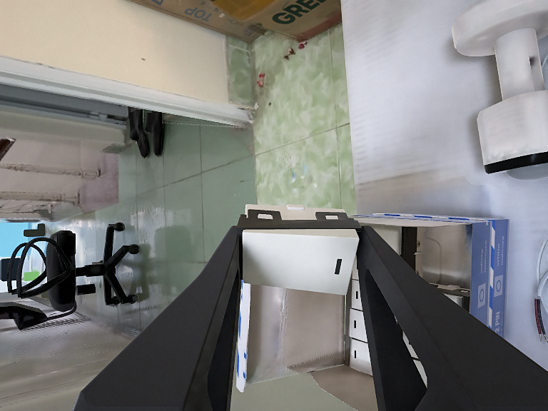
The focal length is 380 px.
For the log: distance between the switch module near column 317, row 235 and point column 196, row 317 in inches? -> Estimated: 2 inches.
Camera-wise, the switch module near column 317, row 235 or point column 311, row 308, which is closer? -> That would be the switch module near column 317, row 235.
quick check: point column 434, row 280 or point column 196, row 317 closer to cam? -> Point column 196, row 317 sits closer.
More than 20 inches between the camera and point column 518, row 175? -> no
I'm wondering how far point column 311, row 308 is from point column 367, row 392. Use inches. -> 3 inches
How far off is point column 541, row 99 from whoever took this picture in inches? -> Estimated at 9 inches.
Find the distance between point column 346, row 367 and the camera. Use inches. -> I'd say 12 inches.
